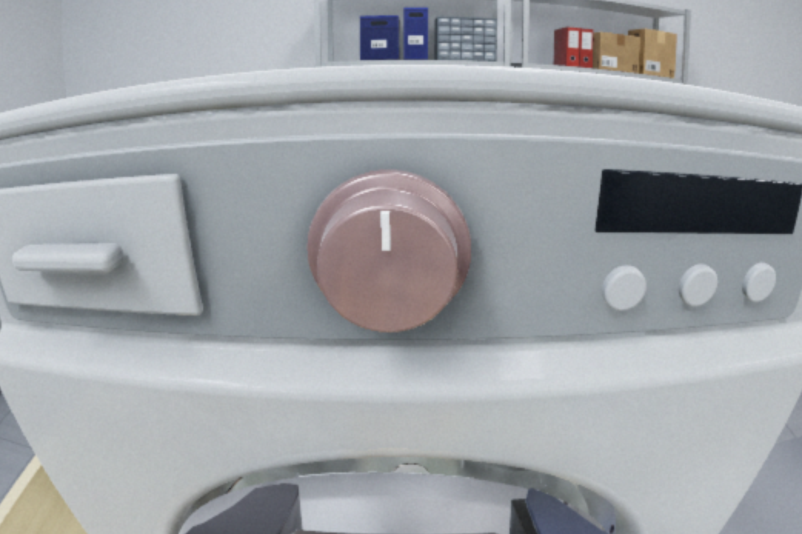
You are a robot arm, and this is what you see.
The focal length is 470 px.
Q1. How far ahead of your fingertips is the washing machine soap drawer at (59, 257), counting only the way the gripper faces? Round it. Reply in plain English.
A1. Along the gripper's pointing direction, the washing machine soap drawer at (59, 257) lies ahead of the fingertips by 2 centimetres.

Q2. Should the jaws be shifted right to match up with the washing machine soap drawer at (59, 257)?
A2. no

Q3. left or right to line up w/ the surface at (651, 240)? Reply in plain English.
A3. From the hand's current position, the surface at (651, 240) is to the right.

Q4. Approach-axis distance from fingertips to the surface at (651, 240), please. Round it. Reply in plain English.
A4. Ignoring sideways offset, the surface at (651, 240) is ahead of the fingertips along the approach axis by 3 centimetres.

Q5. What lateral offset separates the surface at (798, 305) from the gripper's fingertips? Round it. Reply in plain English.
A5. The left/right displacement of the surface at (798, 305) relative to the tool tip is 17 centimetres right.

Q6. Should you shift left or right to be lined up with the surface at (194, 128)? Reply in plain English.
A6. Aligning the TCP with the surface at (194, 128) requires a shift to the left.

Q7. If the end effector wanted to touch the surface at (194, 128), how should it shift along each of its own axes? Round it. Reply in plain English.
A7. In the gripper's frame, the offset from the fingertips to the surface at (194, 128) is 7 centimetres left, 11 centimetres up and 2 centimetres forward.

